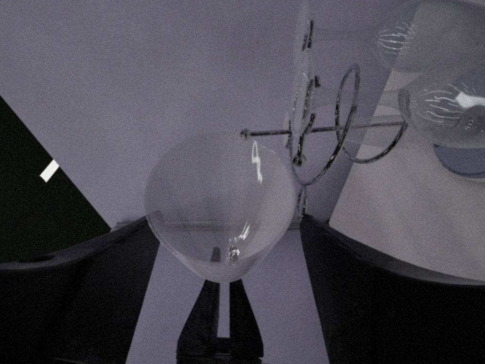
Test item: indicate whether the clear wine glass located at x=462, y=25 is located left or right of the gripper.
right

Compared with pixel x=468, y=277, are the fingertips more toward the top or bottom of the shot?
top

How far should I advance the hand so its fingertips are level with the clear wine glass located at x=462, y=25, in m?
0.22

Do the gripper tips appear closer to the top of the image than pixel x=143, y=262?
yes

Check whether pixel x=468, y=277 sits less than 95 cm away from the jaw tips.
yes

